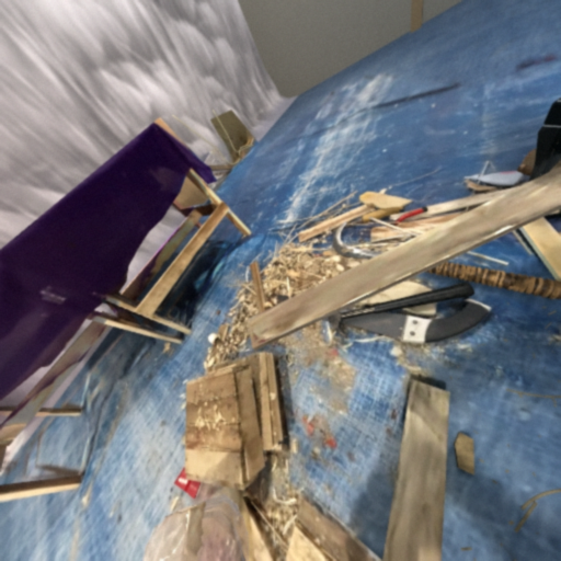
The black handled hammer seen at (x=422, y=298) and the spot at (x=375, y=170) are 28.8 inches apart.
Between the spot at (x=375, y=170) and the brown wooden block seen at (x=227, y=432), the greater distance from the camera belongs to the spot at (x=375, y=170).
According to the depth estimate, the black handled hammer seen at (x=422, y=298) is 18.6 inches from the camera.
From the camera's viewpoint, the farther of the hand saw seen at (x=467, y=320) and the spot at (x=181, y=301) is the spot at (x=181, y=301).
